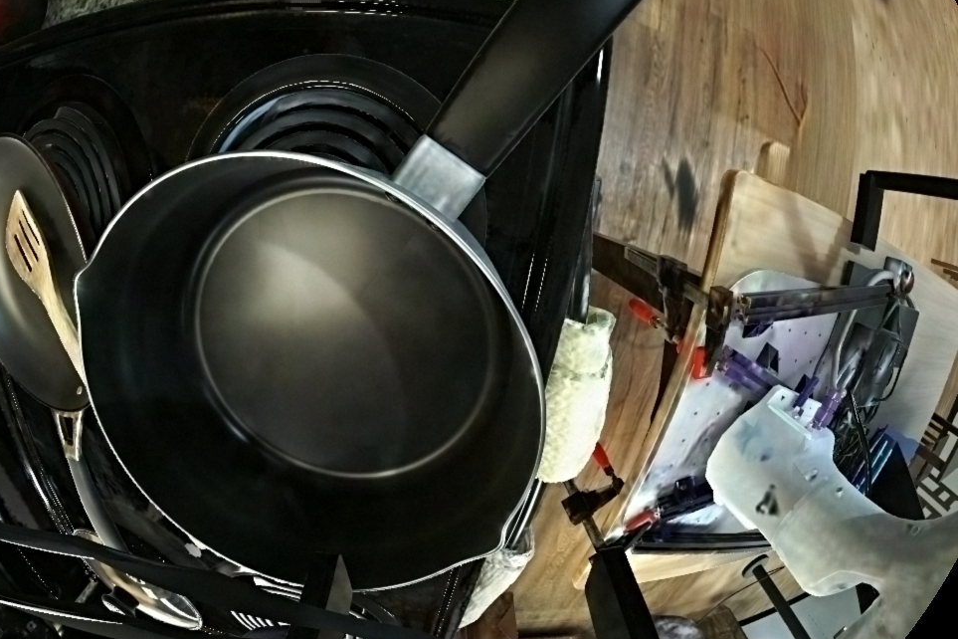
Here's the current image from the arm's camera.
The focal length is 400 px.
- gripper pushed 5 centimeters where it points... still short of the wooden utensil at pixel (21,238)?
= yes
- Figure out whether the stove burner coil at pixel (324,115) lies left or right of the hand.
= left
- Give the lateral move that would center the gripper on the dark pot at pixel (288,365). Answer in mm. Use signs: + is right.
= -99
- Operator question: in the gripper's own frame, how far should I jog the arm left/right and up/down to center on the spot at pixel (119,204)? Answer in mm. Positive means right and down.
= (-221, -107)
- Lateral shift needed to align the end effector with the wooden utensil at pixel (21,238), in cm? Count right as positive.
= -33.3
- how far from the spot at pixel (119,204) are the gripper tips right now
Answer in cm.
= 27.7
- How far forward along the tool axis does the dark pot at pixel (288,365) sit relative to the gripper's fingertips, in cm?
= 12.7
